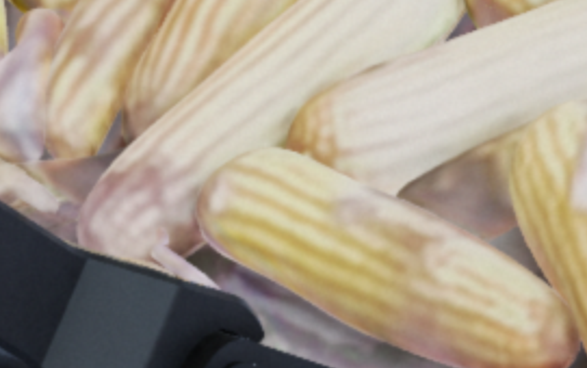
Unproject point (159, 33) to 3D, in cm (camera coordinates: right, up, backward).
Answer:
(-5.4, 6.0, -203.1)

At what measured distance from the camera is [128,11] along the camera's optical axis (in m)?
2.05

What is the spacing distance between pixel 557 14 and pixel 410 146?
87mm

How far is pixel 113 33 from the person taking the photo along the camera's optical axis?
2.04 meters

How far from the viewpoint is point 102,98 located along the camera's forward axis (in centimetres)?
200.9

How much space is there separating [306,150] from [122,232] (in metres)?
0.08

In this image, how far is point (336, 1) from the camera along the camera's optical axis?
2002 millimetres

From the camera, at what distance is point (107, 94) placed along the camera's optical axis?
201.2 cm

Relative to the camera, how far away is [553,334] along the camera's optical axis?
1834 millimetres

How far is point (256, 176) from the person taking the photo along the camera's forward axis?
75.28 inches

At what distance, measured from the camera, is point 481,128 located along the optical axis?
6.410 feet

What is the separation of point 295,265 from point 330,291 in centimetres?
1.9

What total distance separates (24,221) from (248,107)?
575 millimetres

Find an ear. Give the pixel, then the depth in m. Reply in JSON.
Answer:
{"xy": [263, 228], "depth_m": 1.902}

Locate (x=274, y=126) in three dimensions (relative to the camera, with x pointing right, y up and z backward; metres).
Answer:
(-0.008, 0.022, -1.960)
